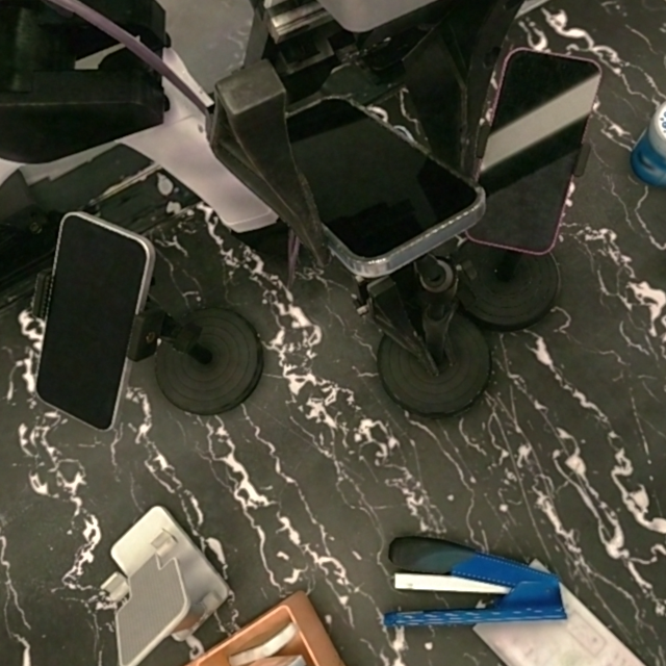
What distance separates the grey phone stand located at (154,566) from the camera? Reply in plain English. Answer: I'd estimate 0.525 meters.
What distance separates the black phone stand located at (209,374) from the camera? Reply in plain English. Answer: I'd estimate 0.612 meters.
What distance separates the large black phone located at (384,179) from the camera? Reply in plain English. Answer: I'd estimate 0.309 meters.
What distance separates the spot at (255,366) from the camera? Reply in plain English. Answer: I'd estimate 0.614 meters.
